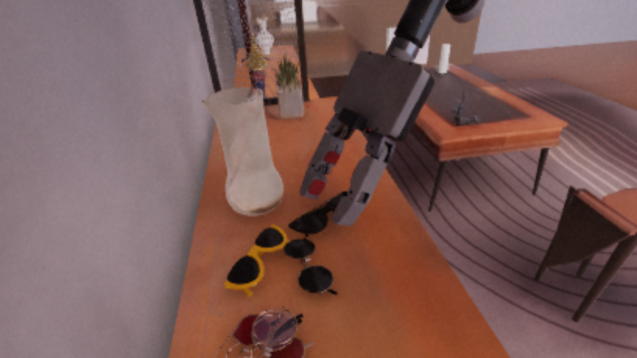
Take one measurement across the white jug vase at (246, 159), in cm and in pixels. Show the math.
Actual size ≈ 21.6 cm
Edge pixels: (231, 88), (258, 214)
Apparent size = √((258 - 231)² + (214 - 88)²) = 129 px
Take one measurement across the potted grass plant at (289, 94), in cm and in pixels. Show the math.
Actual size ≈ 16.8 cm
Edge pixels: (284, 56), (292, 117)
Apparent size = √((292 - 284)² + (117 - 56)²) = 62 px
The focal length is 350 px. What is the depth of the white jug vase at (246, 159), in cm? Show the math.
Depth = focal length · actual size / apparent size = 350 · 21.6 / 129 = 58.6 cm
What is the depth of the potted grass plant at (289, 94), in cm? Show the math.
Depth = focal length · actual size / apparent size = 350 · 16.8 / 62 = 94.8 cm
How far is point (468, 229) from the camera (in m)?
1.826
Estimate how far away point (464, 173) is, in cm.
229.1
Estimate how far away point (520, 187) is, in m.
2.134
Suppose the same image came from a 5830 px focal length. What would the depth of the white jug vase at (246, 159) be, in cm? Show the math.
Depth = focal length · actual size / apparent size = 5830 · 21.6 / 129 = 976.2 cm
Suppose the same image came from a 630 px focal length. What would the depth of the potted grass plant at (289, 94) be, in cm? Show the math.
Depth = focal length · actual size / apparent size = 630 · 16.8 / 62 = 170.7 cm
